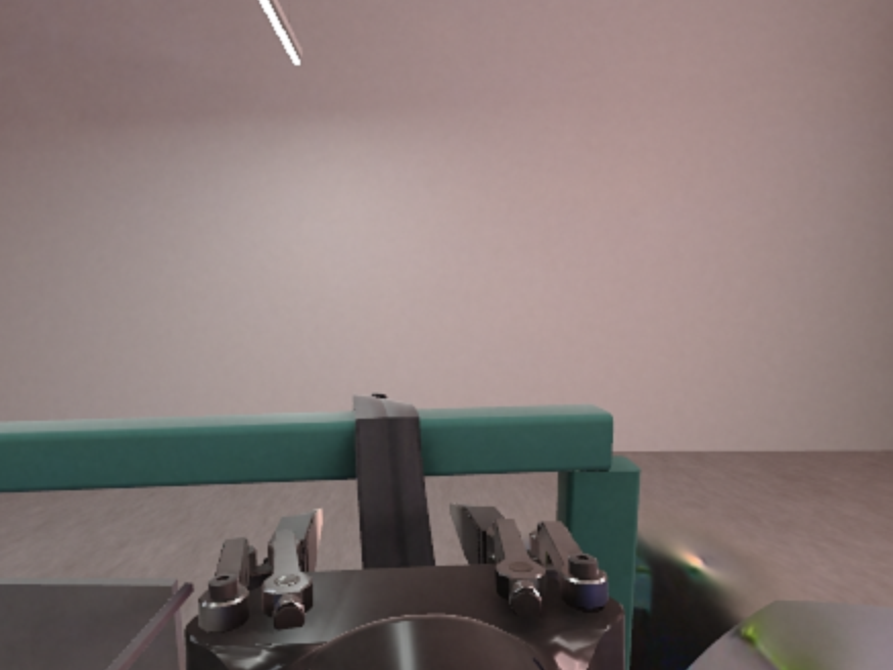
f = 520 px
Side offset from my fingertips to the long black strip?
right 0.006 meters

Fingertips to the spot at pixel (29, 454): how far?
0.169 meters

Distance the end effector must still advance to draw even with the long black strip?
0.014 meters

